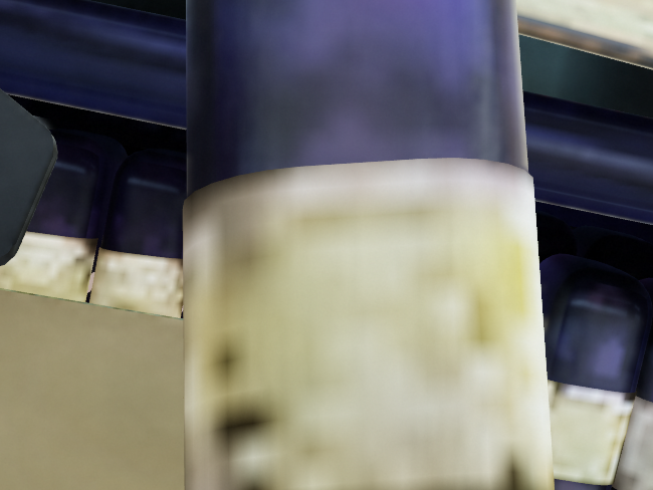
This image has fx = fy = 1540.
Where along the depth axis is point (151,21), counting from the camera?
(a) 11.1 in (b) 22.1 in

a

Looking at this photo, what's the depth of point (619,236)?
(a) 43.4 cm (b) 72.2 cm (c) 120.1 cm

a

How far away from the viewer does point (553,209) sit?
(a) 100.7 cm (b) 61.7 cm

b

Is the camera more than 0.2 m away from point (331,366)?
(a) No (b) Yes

a

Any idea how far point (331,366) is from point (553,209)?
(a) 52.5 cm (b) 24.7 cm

a

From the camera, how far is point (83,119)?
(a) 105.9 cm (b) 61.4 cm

b

